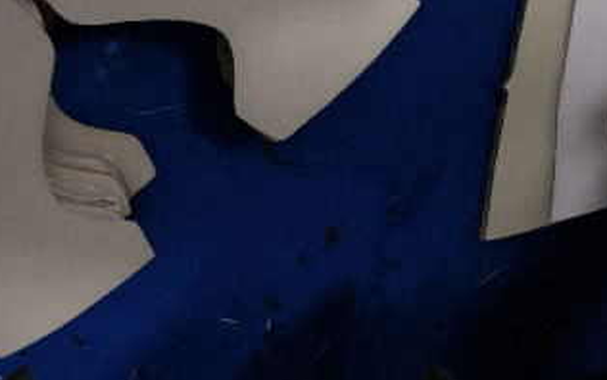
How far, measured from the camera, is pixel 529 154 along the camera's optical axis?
13.48 inches

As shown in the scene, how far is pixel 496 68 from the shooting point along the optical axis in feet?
1.048

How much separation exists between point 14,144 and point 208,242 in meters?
0.112

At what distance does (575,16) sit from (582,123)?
0.060 metres

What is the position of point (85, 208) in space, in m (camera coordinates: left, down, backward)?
(0.098, 0.008, -0.241)

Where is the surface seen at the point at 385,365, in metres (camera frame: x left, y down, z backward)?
(-0.050, 0.114, -0.375)

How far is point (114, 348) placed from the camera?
0.296m

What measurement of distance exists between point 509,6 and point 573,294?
204 millimetres

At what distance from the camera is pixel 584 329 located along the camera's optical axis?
0.429 metres

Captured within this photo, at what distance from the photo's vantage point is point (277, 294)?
0.323m

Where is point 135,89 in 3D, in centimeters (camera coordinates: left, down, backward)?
(7.7, -4.5, -25.1)

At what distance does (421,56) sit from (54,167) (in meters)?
0.185

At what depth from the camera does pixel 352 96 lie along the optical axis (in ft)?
0.965

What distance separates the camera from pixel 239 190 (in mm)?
289

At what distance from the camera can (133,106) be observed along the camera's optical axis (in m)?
0.253

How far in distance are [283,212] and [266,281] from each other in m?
0.042

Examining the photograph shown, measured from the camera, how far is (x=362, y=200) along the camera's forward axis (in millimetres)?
320
